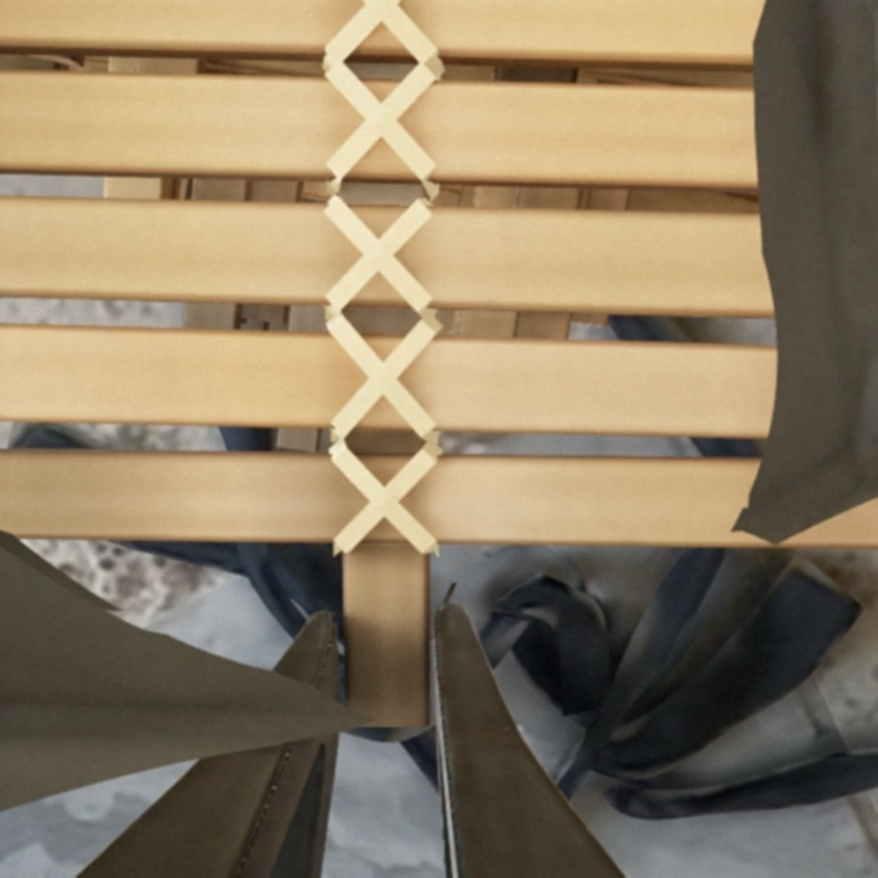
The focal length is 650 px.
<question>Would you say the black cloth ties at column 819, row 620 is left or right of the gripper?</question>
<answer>right</answer>
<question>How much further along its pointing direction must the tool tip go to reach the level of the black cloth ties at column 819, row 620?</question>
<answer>7.8cm</answer>
